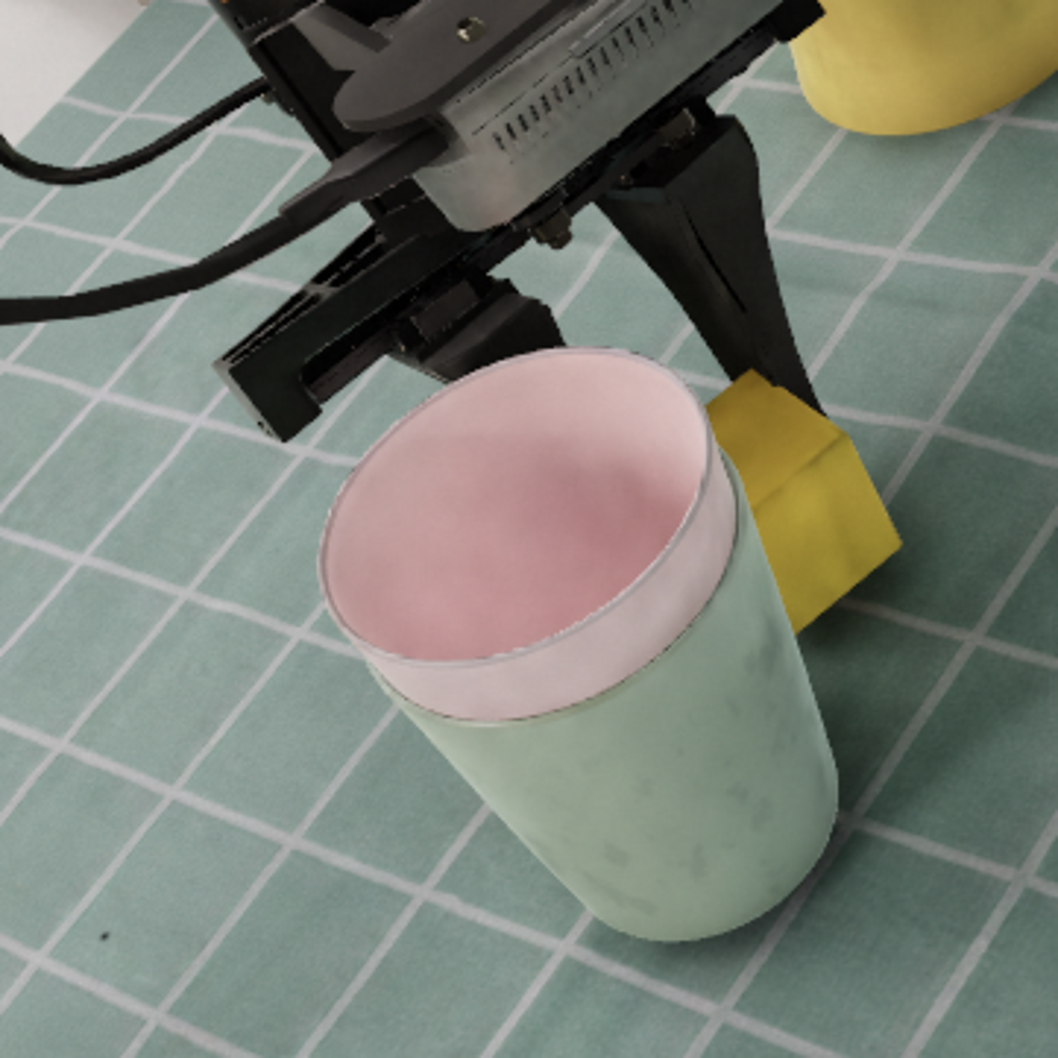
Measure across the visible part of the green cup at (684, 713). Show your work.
Actual size: about 6.3 cm
Endpoints: (505, 823), (796, 646)
Apparent size = sqrt((796 - 505)^2 + (823 - 646)^2) = 341 px
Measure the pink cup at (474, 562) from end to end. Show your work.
Actual size: about 7.5 cm
Endpoints: (341, 629), (715, 442)
Apparent size = sqrt((715 - 341)^2 + (629 - 442)^2) = 418 px
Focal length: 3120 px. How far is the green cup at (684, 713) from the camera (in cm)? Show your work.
Depth = focal length * actual size / apparent size = 3120 * 6.3 / 341 = 57.6 cm
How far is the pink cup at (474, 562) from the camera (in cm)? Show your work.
Depth = focal length * actual size / apparent size = 3120 * 7.5 / 418 = 56.0 cm
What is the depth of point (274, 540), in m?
0.737
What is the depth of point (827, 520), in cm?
62.7
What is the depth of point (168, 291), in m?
0.541
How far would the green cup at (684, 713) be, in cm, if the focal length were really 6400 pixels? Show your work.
Depth = focal length * actual size / apparent size = 6400 * 6.3 / 341 = 118.2 cm
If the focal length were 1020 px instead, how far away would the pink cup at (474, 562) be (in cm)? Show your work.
Depth = focal length * actual size / apparent size = 1020 * 7.5 / 418 = 18.3 cm
